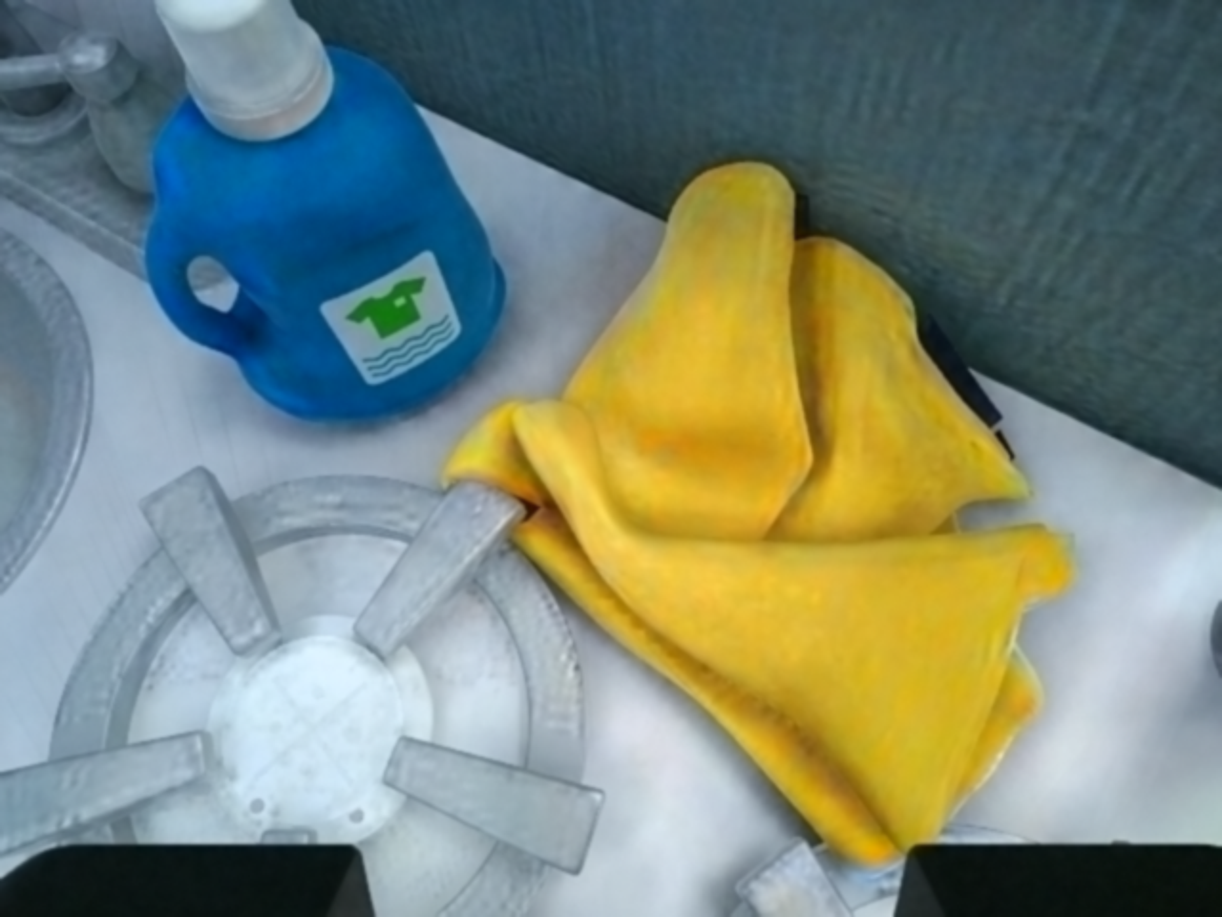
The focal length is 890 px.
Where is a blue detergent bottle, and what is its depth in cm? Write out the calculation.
Pixel: (340, 318)
Edge pixels: (172, 322), (450, 168)
Apparent span = sqrt((450 - 172)^2 + (322 - 168)^2) = 318 px
Physical span ≈ 7.0 cm
Depth = focal length * physical span / apparent span = 890 * 7.0 / 318 = 19.6 cm
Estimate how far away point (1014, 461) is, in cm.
24.5
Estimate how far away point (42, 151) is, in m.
0.270
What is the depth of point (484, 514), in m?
0.217
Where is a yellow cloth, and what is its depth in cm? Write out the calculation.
Pixel: (833, 600)
Edge pixels: (608, 326), (1026, 722)
Apparent span = sqrt((1026 - 608)^2 + (722 - 326)^2) = 576 px
Physical span ≈ 13.9 cm
Depth = focal length * physical span / apparent span = 890 * 13.9 / 576 = 21.5 cm
